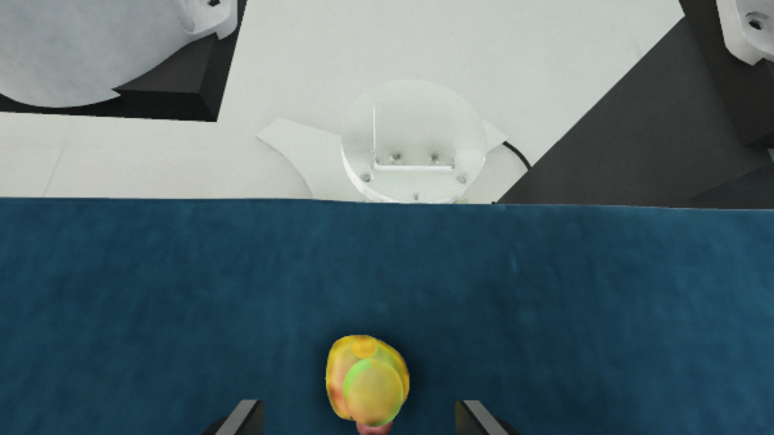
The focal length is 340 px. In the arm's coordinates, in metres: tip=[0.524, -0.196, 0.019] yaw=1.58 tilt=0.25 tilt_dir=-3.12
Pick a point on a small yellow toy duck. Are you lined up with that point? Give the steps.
Small yellow toy duck: pixel (365, 393)
Spot straight below the gripper: (359, 422)
Offset right in the image ≈ 0.002 m
Offset up in the image ≈ 0.010 m
Image right, in the arm's axes = (cos(yaw), sin(yaw)) = (cos(1.58), sin(1.58)) = (-0.009, 1.000)
Image up, in the arm's axes = (-sin(yaw), cos(yaw)) = (-1.000, -0.009)
Move = offset right * image right + offset up * image up = 0.002 * (-0.009, 1.000) + 0.010 * (-1.000, -0.009) = (-0.010, 0.002) m
Target = tip + move = (0.524, -0.196) + (-0.010, 0.002) = (0.514, -0.194) m
Distance to move = sqrt((-0.010)^2 + 0.002^2) = 0.010 m
Lined up (within 0.02 m)? 0.010 < 0.02, so yes
